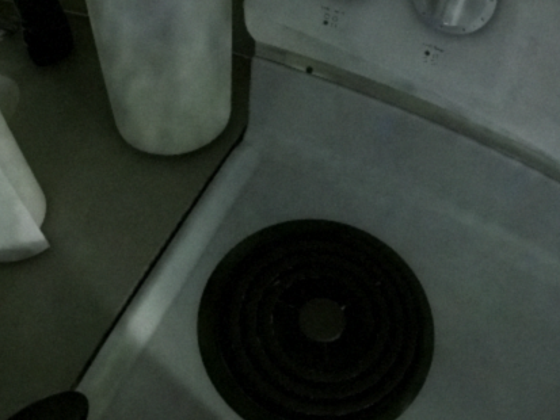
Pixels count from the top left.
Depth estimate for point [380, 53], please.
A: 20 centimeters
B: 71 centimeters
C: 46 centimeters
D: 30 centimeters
D: 30 centimeters
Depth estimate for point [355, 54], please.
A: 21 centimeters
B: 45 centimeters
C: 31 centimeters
C: 31 centimeters
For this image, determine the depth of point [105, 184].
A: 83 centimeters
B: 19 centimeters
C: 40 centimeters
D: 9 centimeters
C: 40 centimeters
